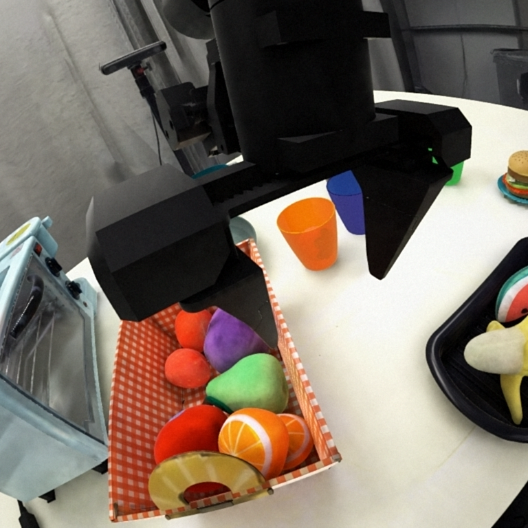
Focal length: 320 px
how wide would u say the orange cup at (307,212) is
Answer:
7.2 cm.
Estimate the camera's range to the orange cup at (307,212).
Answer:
44.2 cm.
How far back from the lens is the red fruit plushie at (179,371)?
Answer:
31.9 cm.
